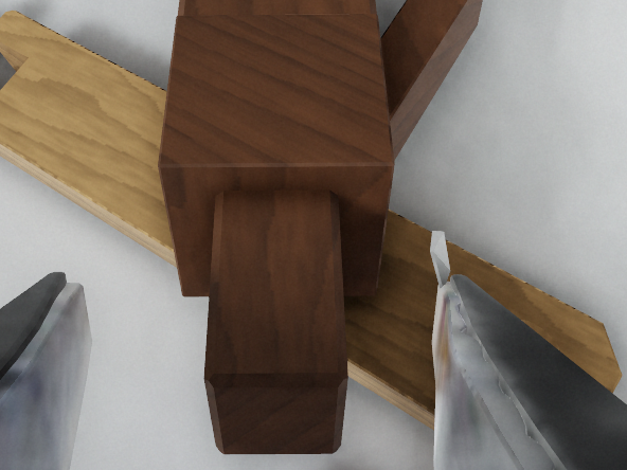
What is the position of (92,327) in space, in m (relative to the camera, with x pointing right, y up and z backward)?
(-0.036, -0.015, -0.136)

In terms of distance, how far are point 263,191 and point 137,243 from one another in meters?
0.052

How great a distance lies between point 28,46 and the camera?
0.145 metres

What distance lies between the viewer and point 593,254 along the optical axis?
0.129 m

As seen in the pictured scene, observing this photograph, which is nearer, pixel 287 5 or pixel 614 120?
pixel 287 5

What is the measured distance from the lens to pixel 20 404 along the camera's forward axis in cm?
6.4

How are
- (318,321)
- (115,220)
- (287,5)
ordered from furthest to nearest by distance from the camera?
1. (115,220)
2. (287,5)
3. (318,321)

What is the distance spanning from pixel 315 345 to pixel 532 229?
60 mm

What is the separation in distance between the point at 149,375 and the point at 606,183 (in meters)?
0.077

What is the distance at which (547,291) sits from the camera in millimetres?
127

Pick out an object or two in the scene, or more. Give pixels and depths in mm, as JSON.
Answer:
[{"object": "side bar", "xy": [70, 87], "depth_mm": 140}, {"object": "dark brown wooden support", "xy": [250, 202], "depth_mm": 94}]

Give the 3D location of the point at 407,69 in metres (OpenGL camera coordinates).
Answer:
(0.012, 0.022, -0.112)

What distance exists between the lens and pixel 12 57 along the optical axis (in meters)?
0.151

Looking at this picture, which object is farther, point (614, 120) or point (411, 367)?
point (614, 120)

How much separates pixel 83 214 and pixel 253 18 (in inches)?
2.16

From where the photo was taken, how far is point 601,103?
13.8 cm

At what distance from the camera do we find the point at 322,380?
0.082 m

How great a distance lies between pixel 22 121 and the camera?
13.9 cm
